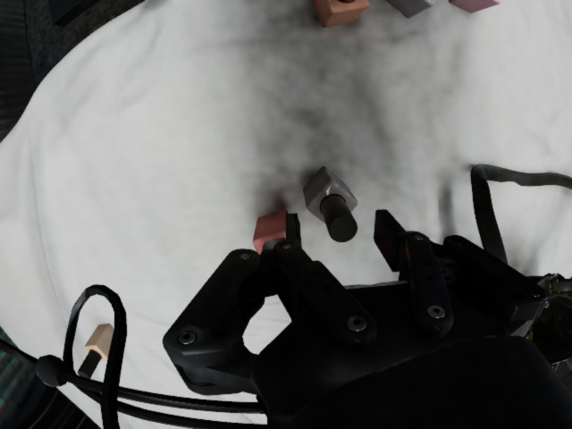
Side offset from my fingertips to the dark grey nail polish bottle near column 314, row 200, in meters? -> left: 0.012 m
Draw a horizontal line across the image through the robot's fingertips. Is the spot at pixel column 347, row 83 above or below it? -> above
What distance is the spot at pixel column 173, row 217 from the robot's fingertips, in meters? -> about 0.148 m
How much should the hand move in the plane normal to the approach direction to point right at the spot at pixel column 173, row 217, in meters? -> left: 0.130 m / down: 0.024 m
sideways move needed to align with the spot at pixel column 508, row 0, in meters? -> right: 0.183 m
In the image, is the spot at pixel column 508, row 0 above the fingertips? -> yes
